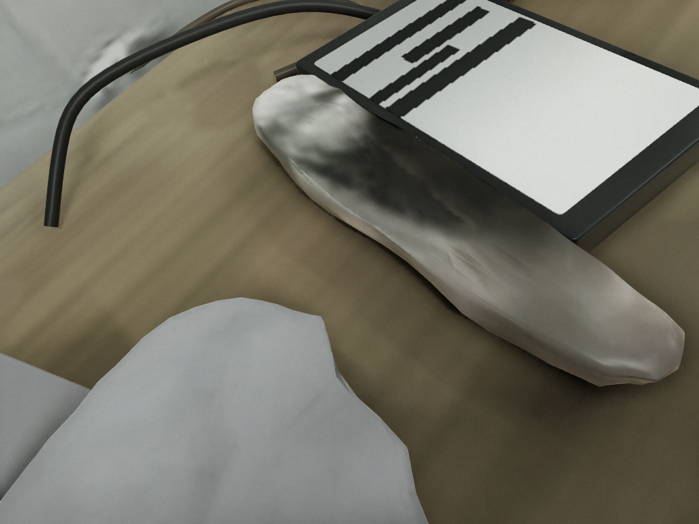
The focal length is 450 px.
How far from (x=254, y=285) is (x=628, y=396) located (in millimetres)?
136

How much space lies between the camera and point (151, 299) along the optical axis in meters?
0.19

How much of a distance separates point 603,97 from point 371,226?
9.9 centimetres

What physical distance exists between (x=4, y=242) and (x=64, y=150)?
0.06 metres

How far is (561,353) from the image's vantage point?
0.417ft

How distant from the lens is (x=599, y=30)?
0.729ft

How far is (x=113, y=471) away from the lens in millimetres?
83

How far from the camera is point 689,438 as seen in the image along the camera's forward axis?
0.13 metres

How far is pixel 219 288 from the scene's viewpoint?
18.9 cm

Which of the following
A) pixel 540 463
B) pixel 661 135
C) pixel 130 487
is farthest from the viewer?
pixel 661 135

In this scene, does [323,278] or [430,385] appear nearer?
[430,385]

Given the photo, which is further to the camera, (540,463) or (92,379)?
(92,379)

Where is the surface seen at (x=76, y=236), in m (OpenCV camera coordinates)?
(-0.134, -0.013, 0.223)

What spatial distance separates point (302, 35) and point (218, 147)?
3.71 inches

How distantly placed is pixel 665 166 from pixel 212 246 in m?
0.17

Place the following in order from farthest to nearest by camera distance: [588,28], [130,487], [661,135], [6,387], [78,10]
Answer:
[78,10], [588,28], [661,135], [6,387], [130,487]

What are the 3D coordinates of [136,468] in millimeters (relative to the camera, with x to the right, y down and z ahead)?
(-39, 38, 83)

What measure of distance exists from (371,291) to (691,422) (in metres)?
0.10

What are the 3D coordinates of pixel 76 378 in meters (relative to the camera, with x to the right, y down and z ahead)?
(-0.109, 0.046, 0.181)

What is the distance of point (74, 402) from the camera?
12.4 centimetres

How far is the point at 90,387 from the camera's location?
17.7 centimetres

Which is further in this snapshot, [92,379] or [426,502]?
[92,379]

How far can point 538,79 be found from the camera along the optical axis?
181 mm
